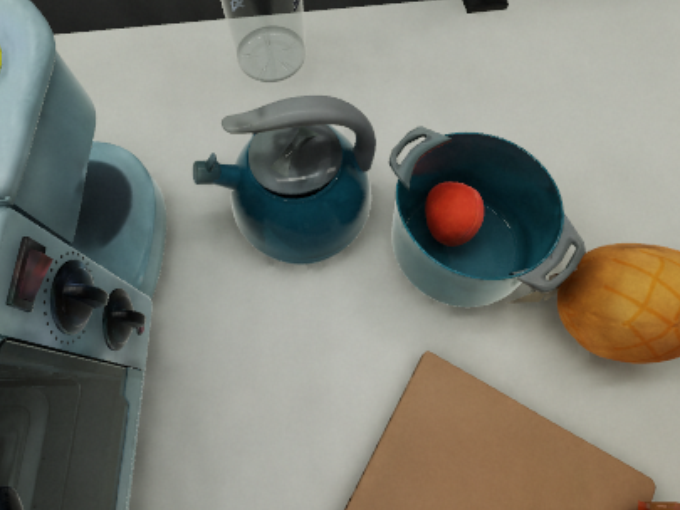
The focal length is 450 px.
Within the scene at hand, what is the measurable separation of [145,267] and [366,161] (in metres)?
0.192

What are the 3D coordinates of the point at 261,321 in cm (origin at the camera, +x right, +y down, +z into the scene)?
(-6.7, 5.3, 37.5)

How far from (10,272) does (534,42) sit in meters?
0.505

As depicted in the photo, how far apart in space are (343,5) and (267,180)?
0.808 meters

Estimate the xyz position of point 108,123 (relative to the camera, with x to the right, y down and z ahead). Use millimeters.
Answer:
(-232, -133, 436)

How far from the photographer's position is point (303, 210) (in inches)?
13.26

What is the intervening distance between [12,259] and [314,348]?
0.228 meters

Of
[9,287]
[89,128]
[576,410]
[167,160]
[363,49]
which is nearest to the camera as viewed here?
[9,287]

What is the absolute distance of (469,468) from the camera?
0.328 m

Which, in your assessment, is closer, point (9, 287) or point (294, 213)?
point (9, 287)

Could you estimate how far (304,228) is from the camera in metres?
0.347

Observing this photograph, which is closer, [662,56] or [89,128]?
[89,128]

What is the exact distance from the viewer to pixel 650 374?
0.369 m

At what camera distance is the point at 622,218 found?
1.352 ft

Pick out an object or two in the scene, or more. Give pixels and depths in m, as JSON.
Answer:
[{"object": "orange toy fruit", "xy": [622, 294], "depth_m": 0.310}, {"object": "teal pot", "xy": [533, 213], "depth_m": 0.366}, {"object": "teal kettle", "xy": [296, 217], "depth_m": 0.340}]

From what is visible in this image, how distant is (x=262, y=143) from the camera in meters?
0.341

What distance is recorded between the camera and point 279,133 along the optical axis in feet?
1.123

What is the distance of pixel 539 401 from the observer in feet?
1.183
